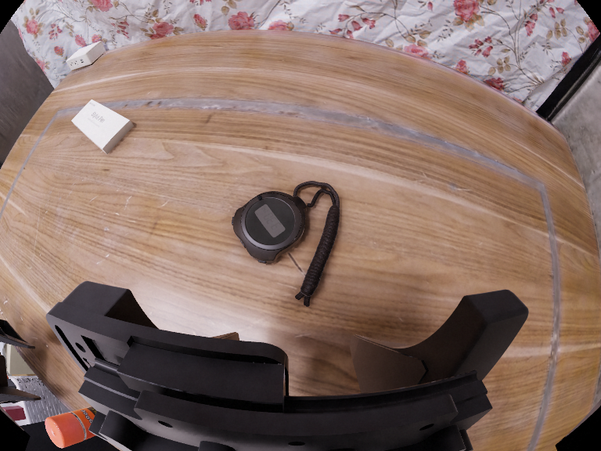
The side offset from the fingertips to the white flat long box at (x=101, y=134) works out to 12 inches left.
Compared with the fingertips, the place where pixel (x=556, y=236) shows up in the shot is higher.
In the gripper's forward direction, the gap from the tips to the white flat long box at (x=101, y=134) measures 8 inches.
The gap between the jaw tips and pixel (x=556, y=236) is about 17 inches.
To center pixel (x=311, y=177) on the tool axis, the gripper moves 1 inch right and 3 inches up.
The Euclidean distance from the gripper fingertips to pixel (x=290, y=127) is 10 inches.
